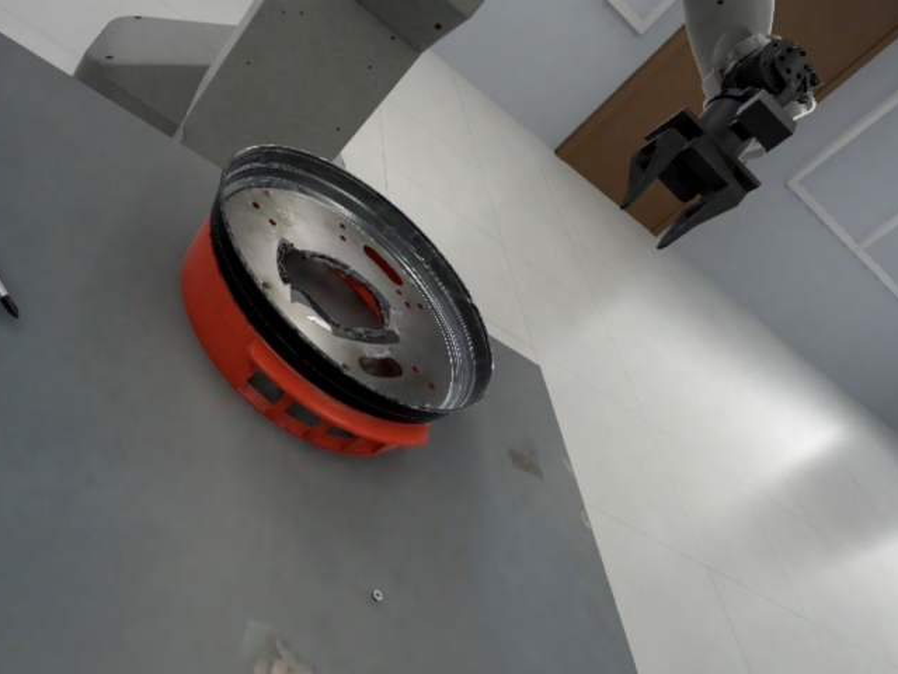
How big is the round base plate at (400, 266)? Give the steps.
Real size ≈ 19.4 cm
Edge pixels: (216, 197), (438, 419)
Apparent size = √((438 - 216)² + (419 - 197)²) = 314 px
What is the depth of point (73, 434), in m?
0.37
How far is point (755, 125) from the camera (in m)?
0.62
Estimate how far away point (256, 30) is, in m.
0.87
